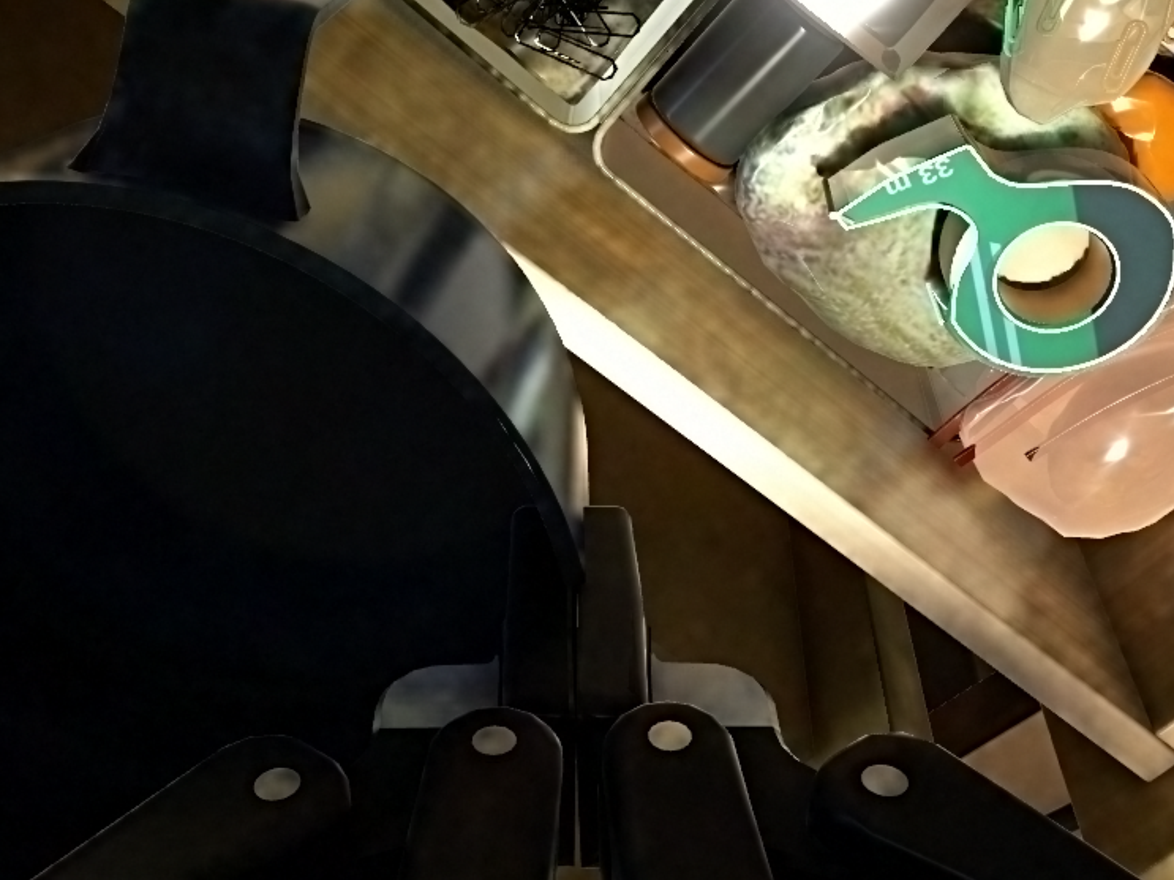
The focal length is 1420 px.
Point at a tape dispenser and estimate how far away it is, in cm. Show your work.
Location: (1110, 259)
Edges: (918, 127), (1137, 344)
Apparent span = sqrt((1137 - 918)^2 + (344 - 127)^2) = 308 px
Physical span ≈ 8.3 cm
Depth = focal length * physical span / apparent span = 1420 * 8.3 / 308 = 38.3 cm
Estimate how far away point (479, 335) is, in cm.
15.4
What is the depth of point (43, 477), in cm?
21.0
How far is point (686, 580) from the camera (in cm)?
41.6
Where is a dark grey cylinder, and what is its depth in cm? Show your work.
Location: (708, 117)
Edges: (694, 42), (775, 116)
Apparent span = sqrt((775 - 694)^2 + (116 - 42)^2) = 110 px
Physical span ≈ 3.1 cm
Depth = focal length * physical span / apparent span = 1420 * 3.1 / 110 = 40.0 cm
